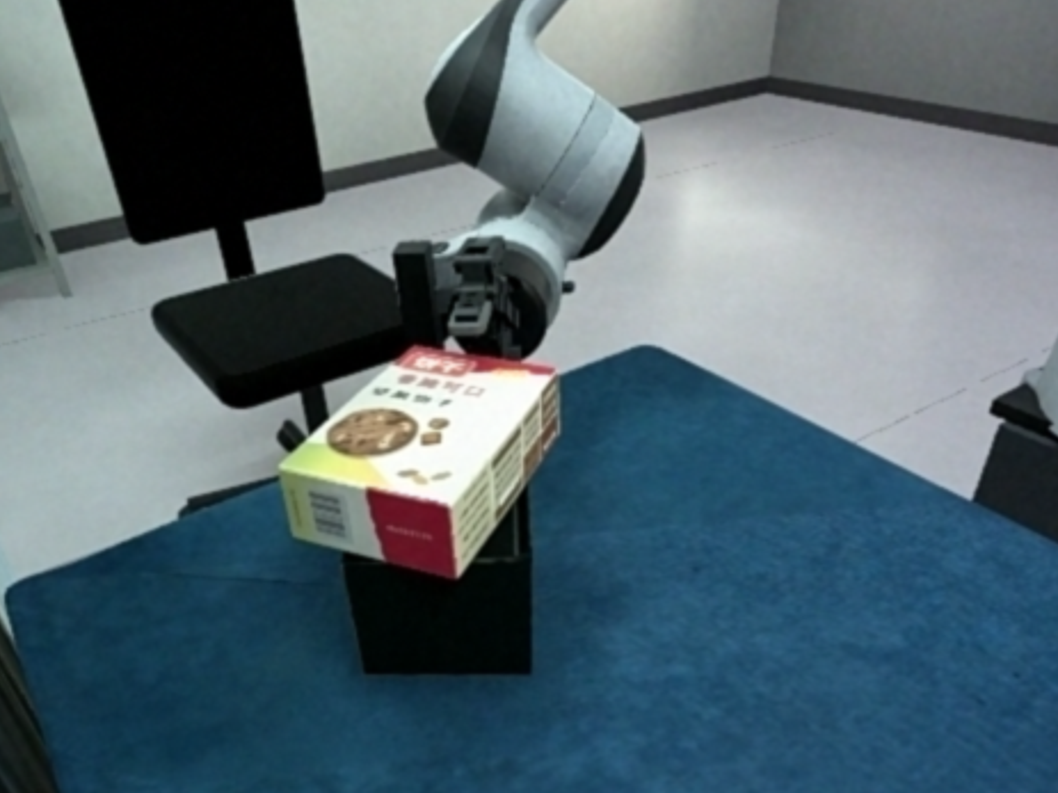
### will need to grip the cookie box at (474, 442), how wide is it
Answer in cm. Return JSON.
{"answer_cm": 11.8}

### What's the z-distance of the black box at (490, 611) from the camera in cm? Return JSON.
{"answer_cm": 46.8}

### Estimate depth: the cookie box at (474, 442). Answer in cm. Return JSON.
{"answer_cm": 44.8}

